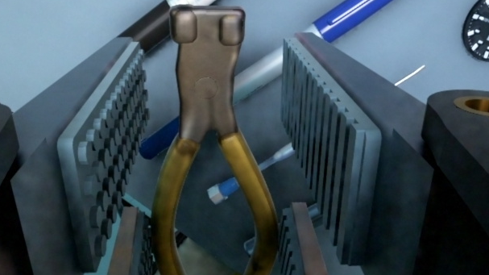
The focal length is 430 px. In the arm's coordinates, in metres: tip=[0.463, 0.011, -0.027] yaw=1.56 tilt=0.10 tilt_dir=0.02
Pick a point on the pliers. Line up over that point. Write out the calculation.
Pliers: pixel (207, 46)
Spot straight below the gripper: (214, 71)
Offset right in the image: about -0.001 m
Offset up in the image: about 0.007 m
Image right, in the arm's axes = (cos(yaw), sin(yaw)) = (cos(1.56), sin(1.56)) = (0.011, 1.000)
Image up, in the arm's axes = (-sin(yaw), cos(yaw)) = (-1.000, 0.011)
Move = offset right * image right + offset up * image up = -0.001 * (0.011, 1.000) + 0.007 * (-1.000, 0.011) = (-0.007, -0.001) m
New position = tip + move = (0.463, 0.011) + (-0.007, -0.001) = (0.456, 0.010) m
Length of the move = sqrt((-0.007)^2 + (-0.001)^2) = 0.007 m
Already lined up (within 0.02 m)? 0.007 < 0.02, so yes
